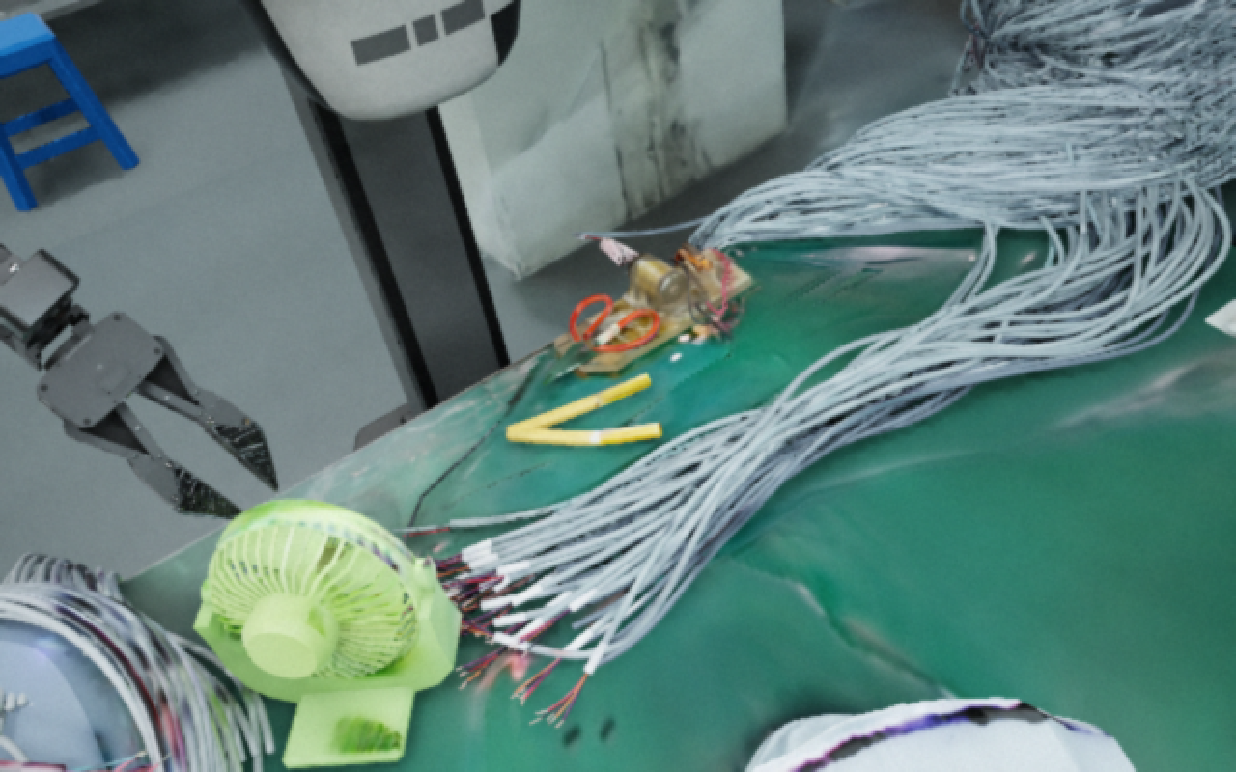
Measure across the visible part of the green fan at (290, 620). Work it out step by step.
Actual size ≈ 17.6 cm
Edges: (208, 573), (414, 692)
Apparent size = √((414 − 208)² + (692 − 573)²) = 238 px
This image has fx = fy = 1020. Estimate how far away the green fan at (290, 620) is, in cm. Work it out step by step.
Distance from the camera = focal length × actual size ÷ apparent size = 1020 × 17.6 ÷ 238 = 75.4 cm
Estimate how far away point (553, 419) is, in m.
0.97
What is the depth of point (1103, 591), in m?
0.75
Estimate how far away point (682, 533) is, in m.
0.81
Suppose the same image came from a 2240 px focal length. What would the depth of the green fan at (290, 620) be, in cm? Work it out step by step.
Distance from the camera = focal length × actual size ÷ apparent size = 2240 × 17.6 ÷ 238 = 165.6 cm
